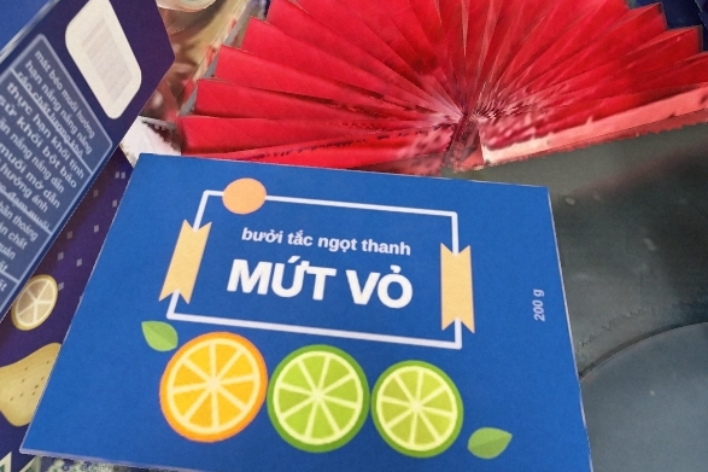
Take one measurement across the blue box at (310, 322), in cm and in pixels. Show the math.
True size ≈ 13.9 cm
Endpoints: (82, 294), (575, 356)
Size in the image = √((575 − 82)² + (356 − 294)²) = 497 px
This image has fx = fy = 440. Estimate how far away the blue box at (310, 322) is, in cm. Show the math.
Depth = focal length × true size / size in the image = 440 × 13.9 / 497 = 12.3 cm
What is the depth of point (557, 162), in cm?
21.2
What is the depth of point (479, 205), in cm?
14.1
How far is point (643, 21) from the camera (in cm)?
24.1
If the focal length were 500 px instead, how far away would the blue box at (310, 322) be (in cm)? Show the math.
Depth = focal length × true size / size in the image = 500 × 13.9 / 497 = 14.0 cm
